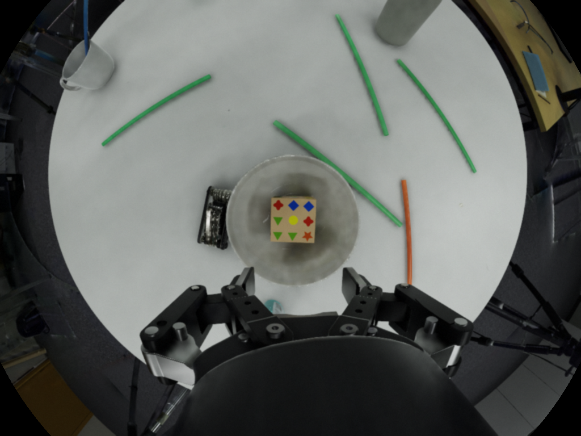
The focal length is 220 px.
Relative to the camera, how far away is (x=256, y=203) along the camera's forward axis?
30.4cm

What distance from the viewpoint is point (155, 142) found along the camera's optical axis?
313 mm

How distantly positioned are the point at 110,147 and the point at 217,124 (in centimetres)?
22.7

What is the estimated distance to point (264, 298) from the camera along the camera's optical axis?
342 millimetres

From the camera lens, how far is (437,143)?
0.313 meters

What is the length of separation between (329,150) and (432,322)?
0.282 meters

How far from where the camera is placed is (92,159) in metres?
0.314

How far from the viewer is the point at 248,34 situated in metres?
0.292

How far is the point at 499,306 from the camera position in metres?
0.487

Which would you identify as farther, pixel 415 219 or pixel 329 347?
pixel 415 219

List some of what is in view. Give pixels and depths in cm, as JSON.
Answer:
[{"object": "puzzle cube", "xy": [288, 213], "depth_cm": 26.3}, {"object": "white mug", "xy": [87, 67], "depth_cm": 21.4}, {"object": "green straw", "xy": [295, 137], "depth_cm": 30.6}]

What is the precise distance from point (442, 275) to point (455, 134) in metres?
0.260

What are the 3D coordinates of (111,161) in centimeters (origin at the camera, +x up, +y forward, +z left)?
(10.6, 31.5, 33.6)

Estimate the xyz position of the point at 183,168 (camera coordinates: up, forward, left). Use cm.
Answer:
(7.8, 31.9, 16.9)

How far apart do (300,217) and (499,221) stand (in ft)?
1.436

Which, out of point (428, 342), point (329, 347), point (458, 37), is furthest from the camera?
point (458, 37)

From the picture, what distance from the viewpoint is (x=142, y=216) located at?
1.073 ft

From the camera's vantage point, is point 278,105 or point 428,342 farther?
point 278,105
